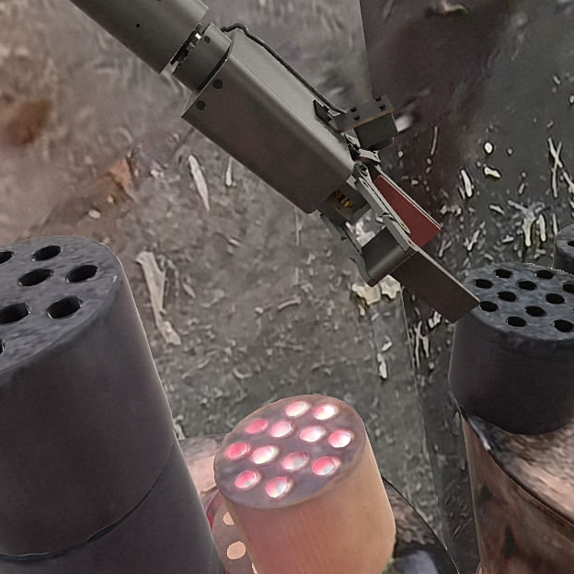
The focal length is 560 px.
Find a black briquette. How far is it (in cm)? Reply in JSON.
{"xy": [546, 335], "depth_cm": 38.2}
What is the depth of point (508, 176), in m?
0.644
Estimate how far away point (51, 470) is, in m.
0.201
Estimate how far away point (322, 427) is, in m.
0.361
